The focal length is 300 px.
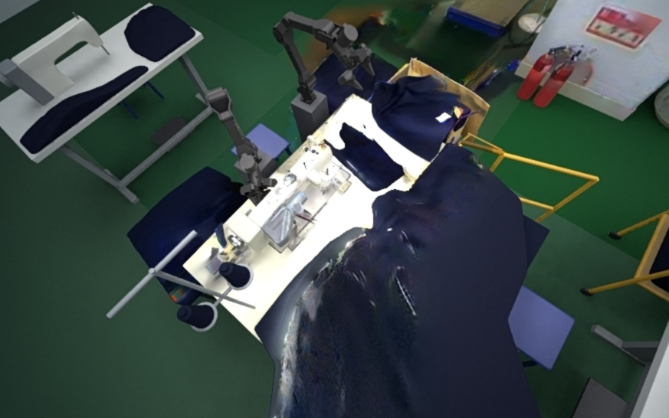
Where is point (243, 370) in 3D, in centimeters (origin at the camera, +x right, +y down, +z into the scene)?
(-52.2, 93.5, 173.1)

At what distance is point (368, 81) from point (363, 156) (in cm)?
68.2

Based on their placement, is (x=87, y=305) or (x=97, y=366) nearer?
(x=97, y=366)

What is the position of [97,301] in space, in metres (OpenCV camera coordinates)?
(-1.535, 0.601, 1.974)

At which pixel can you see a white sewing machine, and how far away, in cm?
[272,213], 112.5 cm

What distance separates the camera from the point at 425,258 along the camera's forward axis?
1087 millimetres

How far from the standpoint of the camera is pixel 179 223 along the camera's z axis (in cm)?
155.3

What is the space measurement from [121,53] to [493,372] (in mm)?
2542

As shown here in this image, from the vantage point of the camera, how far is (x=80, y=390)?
1761mm

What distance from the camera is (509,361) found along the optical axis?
0.996 m

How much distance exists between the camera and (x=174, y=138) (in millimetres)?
2372

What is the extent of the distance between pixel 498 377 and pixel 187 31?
7.821 ft

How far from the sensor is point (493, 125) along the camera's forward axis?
229.5 centimetres

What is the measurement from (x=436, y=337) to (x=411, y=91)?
1.153 metres

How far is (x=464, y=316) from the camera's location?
1.019 meters

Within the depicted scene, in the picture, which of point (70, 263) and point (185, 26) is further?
point (70, 263)

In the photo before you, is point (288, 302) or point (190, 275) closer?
point (288, 302)

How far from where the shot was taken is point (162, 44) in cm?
184.5
